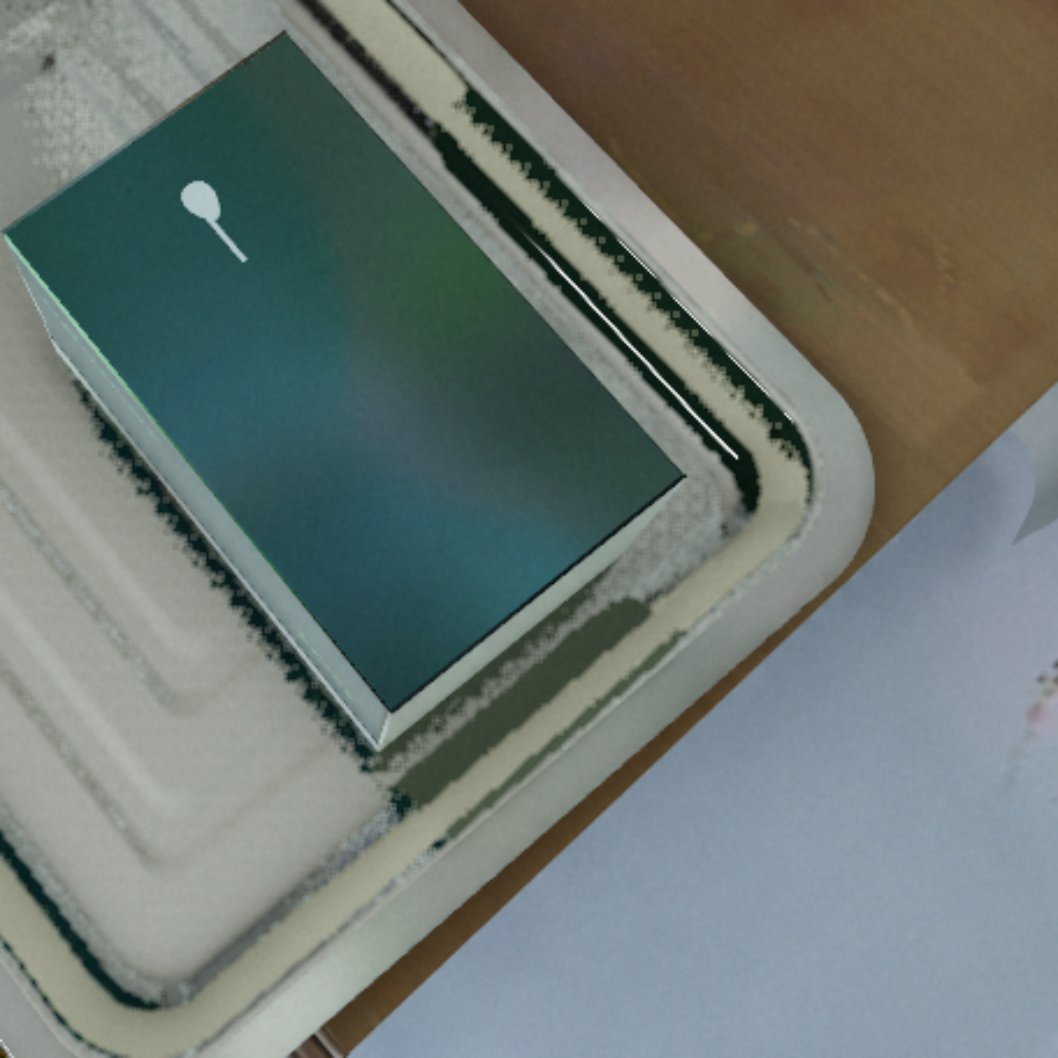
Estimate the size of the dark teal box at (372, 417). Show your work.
Real size ≈ 14.6 cm
Endpoints: (141, 131), (538, 621)
Apparent size = √((538 - 141)² + (621 - 131)²) = 631 px
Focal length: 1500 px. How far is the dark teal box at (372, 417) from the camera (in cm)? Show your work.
Distance from the camera = focal length × real size / apparent size = 1500 × 14.6 / 631 = 34.7 cm
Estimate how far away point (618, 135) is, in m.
0.44
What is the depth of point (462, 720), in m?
0.40
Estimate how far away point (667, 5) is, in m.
0.45
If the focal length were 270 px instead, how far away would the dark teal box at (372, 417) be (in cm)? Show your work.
Distance from the camera = focal length × real size / apparent size = 270 × 14.6 / 631 = 6.2 cm
